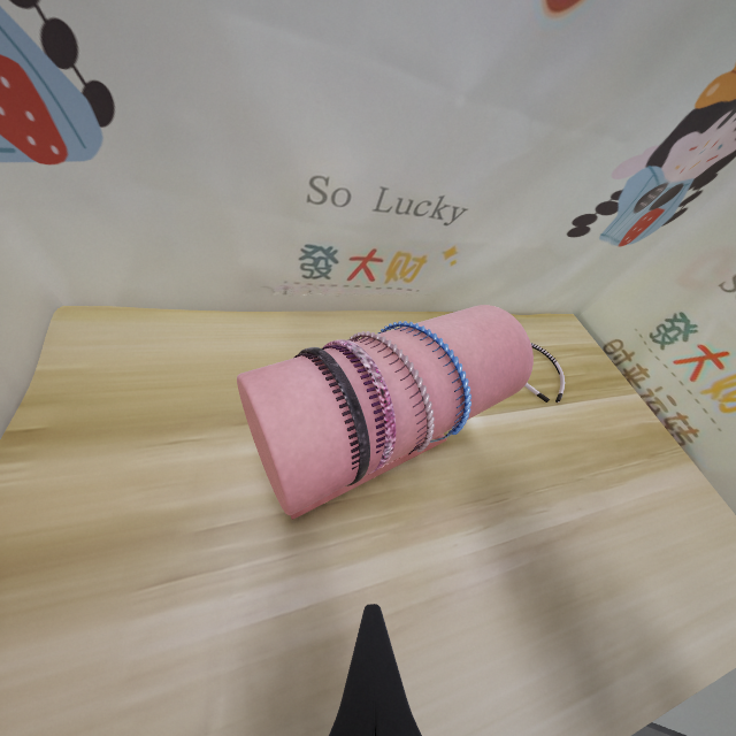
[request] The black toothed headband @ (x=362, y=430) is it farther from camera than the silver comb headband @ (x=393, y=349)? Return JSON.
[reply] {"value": false}
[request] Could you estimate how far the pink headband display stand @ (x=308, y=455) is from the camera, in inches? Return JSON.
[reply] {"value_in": 7.5}
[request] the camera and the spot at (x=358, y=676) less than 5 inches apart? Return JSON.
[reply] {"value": true}
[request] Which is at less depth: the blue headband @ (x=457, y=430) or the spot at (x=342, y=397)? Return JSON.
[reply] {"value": "spot at (x=342, y=397)"}
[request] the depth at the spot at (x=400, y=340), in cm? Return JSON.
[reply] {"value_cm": 25.6}
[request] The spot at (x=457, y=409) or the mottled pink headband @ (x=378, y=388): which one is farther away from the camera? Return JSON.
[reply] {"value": "spot at (x=457, y=409)"}
